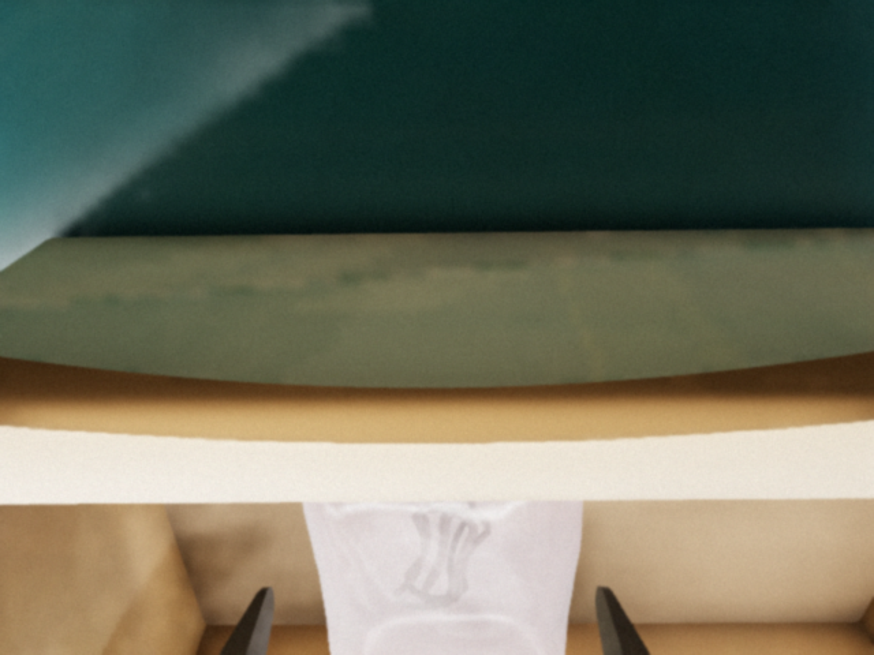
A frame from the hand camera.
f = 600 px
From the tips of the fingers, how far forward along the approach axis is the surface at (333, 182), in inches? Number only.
0.9
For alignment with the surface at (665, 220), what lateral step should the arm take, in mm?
36 to the right
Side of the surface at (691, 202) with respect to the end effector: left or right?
right
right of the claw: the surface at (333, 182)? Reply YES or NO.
NO
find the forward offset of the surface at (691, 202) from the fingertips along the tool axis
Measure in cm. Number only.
2.2
